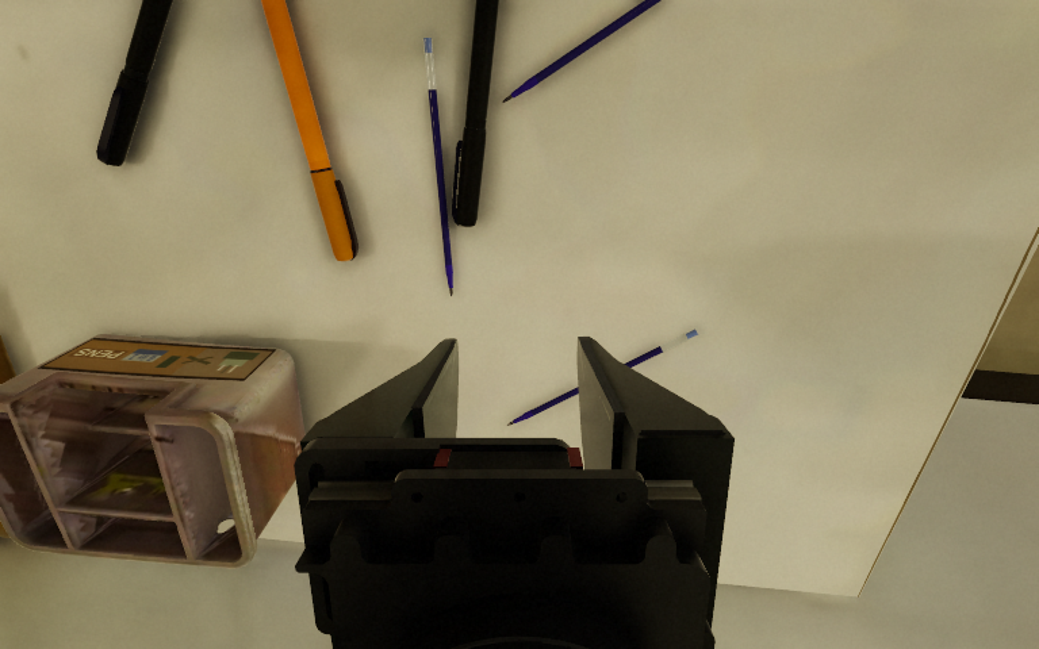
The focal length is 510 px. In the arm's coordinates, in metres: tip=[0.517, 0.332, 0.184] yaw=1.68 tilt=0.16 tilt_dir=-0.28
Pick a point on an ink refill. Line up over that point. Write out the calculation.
Ink refill: at (562, 64)
Where the gripper would land: (531, 276)
Offset right in the image ~ 0.013 m
Offset up in the image ~ 0.108 m
Image right, in the arm's axes = (cos(yaw), sin(yaw)) = (cos(1.68), sin(1.68)) = (-0.109, 0.994)
Image up, in the arm's axes = (-sin(yaw), cos(yaw)) = (-0.994, -0.109)
Move = offset right * image right + offset up * image up = 0.013 * (-0.109, 0.994) + 0.108 * (-0.994, -0.109) = (-0.109, 0.001) m
Target = tip + move = (0.517, 0.332) + (-0.109, 0.001) = (0.408, 0.333) m
Length of the move = sqrt((-0.109)**2 + 0.001**2) = 0.109 m
Lined up to begin with (within 0.02 m)? 0.109 >= 0.02, so no
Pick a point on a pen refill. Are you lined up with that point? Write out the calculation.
Pen refill: at (428, 57)
Where the gripper would land: (531, 276)
Offset right in the image ~ -0.051 m
Offset up in the image ~ 0.110 m
Image right, in the arm's axes = (cos(yaw), sin(yaw)) = (cos(1.68), sin(1.68)) = (-0.109, 0.994)
Image up, in the arm's axes = (-sin(yaw), cos(yaw)) = (-0.994, -0.109)
Move = offset right * image right + offset up * image up = -0.051 * (-0.109, 0.994) + 0.110 * (-0.994, -0.109) = (-0.104, -0.063) m
Target = tip + move = (0.517, 0.332) + (-0.104, -0.063) = (0.413, 0.269) m
Length of the move = sqrt((-0.104)**2 + (-0.063)**2) = 0.122 m
Lined up (within 0.02 m)? 0.122 >= 0.02, so no
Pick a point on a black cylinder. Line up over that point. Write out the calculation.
Black cylinder: at (123, 130)
Where the gripper would land: (531, 276)
Offset right in the image ~ -0.210 m
Offset up in the image ~ 0.077 m
Image right, in the arm's axes = (cos(yaw), sin(yaw)) = (cos(1.68), sin(1.68)) = (-0.109, 0.994)
Image up, in the arm's axes = (-sin(yaw), cos(yaw)) = (-0.994, -0.109)
Move = offset right * image right + offset up * image up = -0.210 * (-0.109, 0.994) + 0.077 * (-0.994, -0.109) = (-0.054, -0.217) m
Target = tip + move = (0.517, 0.332) + (-0.054, -0.217) = (0.463, 0.115) m
Length of the move = sqrt((-0.054)**2 + (-0.217)**2) = 0.224 m
Lined up to begin with (within 0.02 m)? 0.224 >= 0.02, so no
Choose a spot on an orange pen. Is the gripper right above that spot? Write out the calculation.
Orange pen: at (291, 50)
Where the gripper would land: (531, 276)
Offset right in the image ~ -0.115 m
Offset up in the image ~ 0.113 m
Image right, in the arm's axes = (cos(yaw), sin(yaw)) = (cos(1.68), sin(1.68)) = (-0.109, 0.994)
Image up, in the arm's axes = (-sin(yaw), cos(yaw)) = (-0.994, -0.109)
Move = offset right * image right + offset up * image up = -0.115 * (-0.109, 0.994) + 0.113 * (-0.994, -0.109) = (-0.100, -0.127) m
Target = tip + move = (0.517, 0.332) + (-0.100, -0.127) = (0.417, 0.205) m
Length of the move = sqrt((-0.100)**2 + (-0.127)**2) = 0.162 m
Lined up (within 0.02 m)? 0.162 >= 0.02, so no
